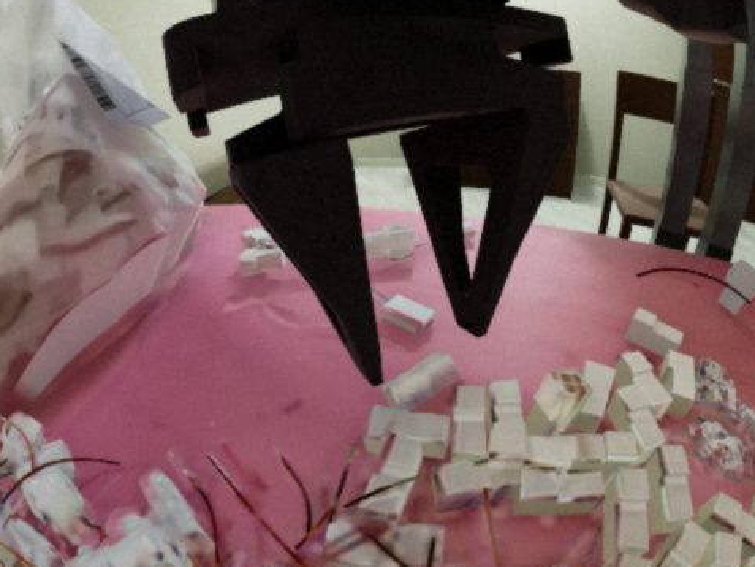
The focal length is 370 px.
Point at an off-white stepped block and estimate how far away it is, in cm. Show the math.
Pixel: (431, 374)
Opposite edges: (387, 402), (454, 361)
Size in the image = √((454 - 387)² + (402 - 361)²) = 79 px
True size ≈ 2.6 cm
Distance = focal length × true size / size in the image = 370 × 2.6 / 79 = 12.2 cm
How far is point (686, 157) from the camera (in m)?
0.41
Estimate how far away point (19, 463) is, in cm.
8.1
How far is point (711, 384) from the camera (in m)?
0.11
